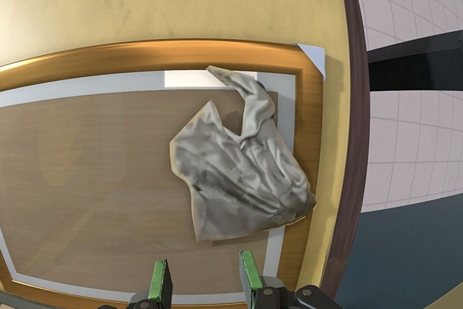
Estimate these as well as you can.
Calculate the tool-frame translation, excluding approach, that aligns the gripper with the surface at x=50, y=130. Shift 0.166 meters left and 0.087 meters up.
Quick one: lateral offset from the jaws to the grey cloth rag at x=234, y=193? Should be 0.033 meters right.
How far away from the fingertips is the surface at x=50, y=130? Close to 0.213 meters.
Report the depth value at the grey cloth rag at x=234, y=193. Estimated at 0.227 meters.
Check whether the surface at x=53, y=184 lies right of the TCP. no
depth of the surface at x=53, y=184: Around 0.237 meters.
